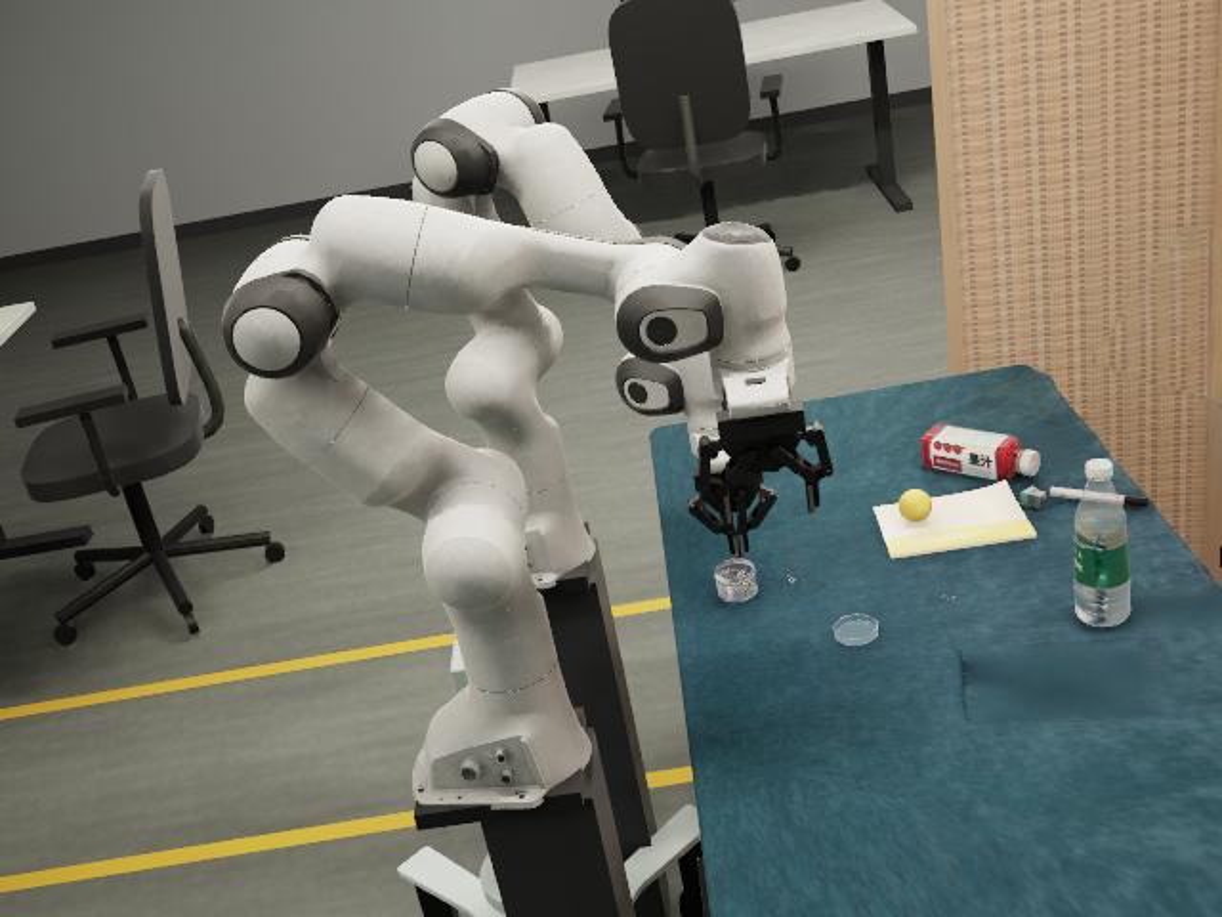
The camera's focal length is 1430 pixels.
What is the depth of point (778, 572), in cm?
209.0
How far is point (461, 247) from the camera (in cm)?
143.7
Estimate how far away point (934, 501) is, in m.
2.180
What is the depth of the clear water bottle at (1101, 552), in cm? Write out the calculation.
Actual size ≈ 6.3 cm
Opposite edges: (1075, 552), (1128, 552)
Size in the image = 1128 - 1075 = 53 px
Depth = focal length * actual size / size in the image = 1430 * 6.3 / 53 = 170.0 cm
